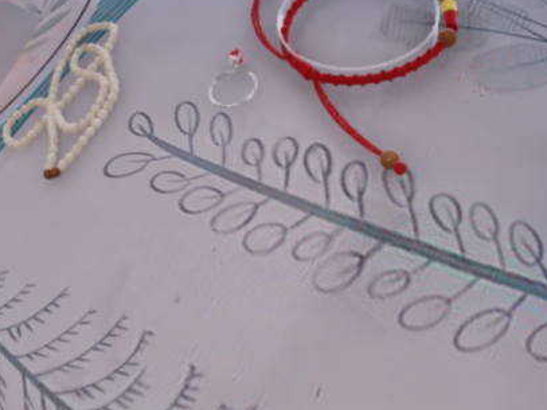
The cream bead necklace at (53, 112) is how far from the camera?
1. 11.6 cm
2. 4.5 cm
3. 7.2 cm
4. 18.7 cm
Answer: 4
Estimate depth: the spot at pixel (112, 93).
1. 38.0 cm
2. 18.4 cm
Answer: 2
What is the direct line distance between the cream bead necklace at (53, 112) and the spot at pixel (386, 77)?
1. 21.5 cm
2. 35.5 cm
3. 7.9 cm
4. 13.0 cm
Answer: 4
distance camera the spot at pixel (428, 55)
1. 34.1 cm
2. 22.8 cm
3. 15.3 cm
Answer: 3
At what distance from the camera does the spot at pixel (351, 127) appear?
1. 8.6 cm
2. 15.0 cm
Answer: 2
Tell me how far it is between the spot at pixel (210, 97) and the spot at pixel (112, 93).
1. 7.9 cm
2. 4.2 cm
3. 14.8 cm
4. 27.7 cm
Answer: 2
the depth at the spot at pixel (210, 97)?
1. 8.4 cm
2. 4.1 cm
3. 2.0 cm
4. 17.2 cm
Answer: 4
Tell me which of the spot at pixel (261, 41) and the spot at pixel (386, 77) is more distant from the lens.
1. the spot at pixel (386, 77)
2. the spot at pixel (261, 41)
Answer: 2
